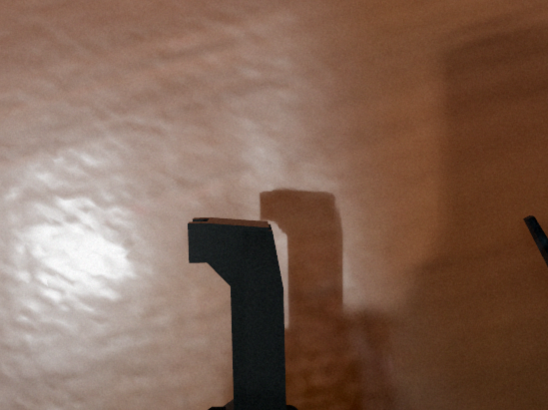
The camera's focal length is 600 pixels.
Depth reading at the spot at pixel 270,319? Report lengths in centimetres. From where the picture was taken, the spot at pixel 270,319 is about 9.7 centimeters away.
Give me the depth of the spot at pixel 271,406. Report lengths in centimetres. The photo places the spot at pixel 271,406 at a depth of 9.8 centimeters.
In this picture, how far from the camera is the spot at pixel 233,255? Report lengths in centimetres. The spot at pixel 233,255 has a depth from the camera of 9.9 centimeters.
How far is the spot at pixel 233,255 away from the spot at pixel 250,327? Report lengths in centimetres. The 3D distance between the spot at pixel 233,255 and the spot at pixel 250,327 comes to 1.2 centimeters.
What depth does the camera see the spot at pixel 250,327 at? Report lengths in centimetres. The spot at pixel 250,327 appears at a camera distance of 9.7 centimeters.
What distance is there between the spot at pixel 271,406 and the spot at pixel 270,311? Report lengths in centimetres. The spot at pixel 271,406 and the spot at pixel 270,311 are 1.6 centimeters apart.
